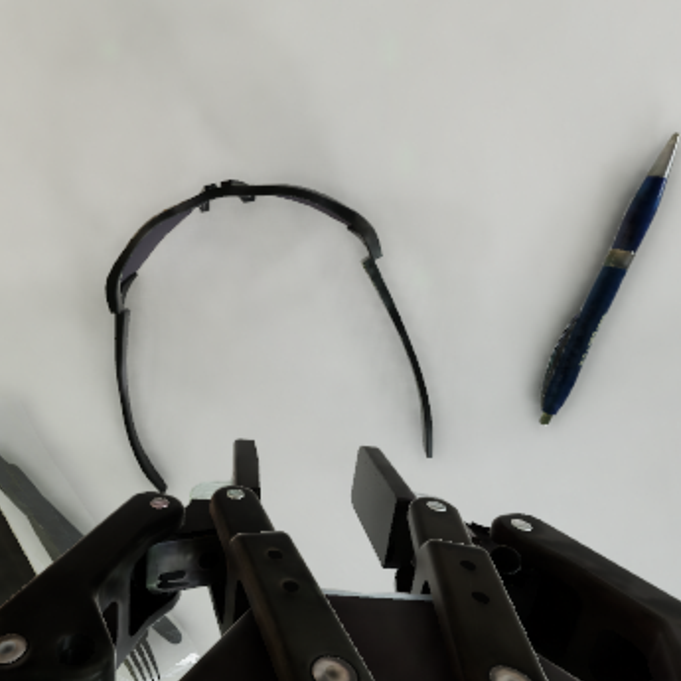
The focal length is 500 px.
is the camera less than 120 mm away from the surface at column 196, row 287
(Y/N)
N

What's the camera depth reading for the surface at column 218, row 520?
106 mm

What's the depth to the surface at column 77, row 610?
69 mm

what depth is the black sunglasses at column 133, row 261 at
248 mm

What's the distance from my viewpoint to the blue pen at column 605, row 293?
281 mm

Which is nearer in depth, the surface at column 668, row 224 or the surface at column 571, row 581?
the surface at column 571, row 581

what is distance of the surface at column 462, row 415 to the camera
297 mm

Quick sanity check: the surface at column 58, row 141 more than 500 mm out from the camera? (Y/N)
N

